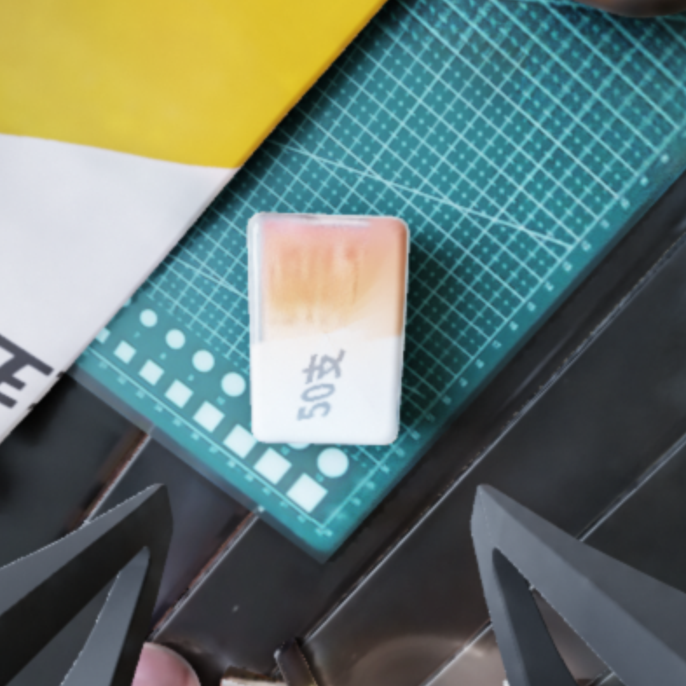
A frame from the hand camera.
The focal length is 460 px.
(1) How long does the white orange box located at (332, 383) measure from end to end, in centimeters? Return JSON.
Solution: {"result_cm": 7.7}
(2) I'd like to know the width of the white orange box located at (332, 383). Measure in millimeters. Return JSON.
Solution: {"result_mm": 52}
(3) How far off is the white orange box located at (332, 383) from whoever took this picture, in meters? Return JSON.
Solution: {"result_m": 0.159}
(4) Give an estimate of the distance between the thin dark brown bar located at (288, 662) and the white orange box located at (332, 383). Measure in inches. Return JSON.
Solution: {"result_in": 5.5}
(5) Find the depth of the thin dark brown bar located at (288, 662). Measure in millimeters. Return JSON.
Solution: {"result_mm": 212}
